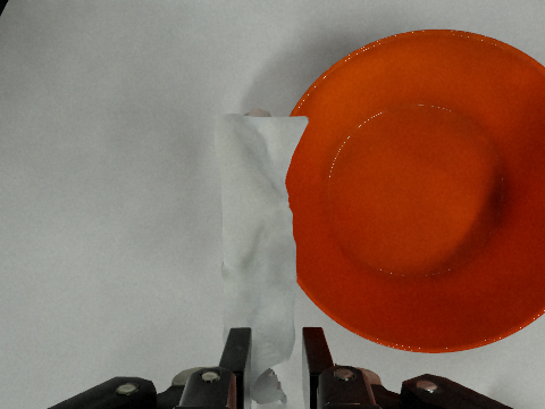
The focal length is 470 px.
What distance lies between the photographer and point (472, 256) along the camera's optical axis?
31.4cm

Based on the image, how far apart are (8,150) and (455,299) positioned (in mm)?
341

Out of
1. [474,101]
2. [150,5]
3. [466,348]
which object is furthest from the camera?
[150,5]

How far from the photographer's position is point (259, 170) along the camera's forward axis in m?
0.167

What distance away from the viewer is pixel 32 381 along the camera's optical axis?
377mm

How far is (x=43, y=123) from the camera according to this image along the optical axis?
36.2 centimetres

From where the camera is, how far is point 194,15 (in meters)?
0.339

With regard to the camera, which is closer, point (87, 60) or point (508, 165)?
point (508, 165)

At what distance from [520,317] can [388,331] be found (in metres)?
0.070

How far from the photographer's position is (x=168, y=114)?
346 mm

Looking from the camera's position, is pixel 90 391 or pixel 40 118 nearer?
pixel 90 391

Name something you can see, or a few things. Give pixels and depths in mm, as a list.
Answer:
- orange bowl [388, 209]: 323 mm
- white crumpled tissue [271, 265]: 170 mm

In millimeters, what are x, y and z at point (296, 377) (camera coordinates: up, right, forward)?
(-126, 18, 343)

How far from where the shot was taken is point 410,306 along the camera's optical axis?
0.294 meters

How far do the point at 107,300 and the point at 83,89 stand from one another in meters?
0.160

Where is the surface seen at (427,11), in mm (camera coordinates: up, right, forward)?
(128, 103, 315)

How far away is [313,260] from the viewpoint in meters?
0.289

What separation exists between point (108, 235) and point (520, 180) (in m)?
0.289
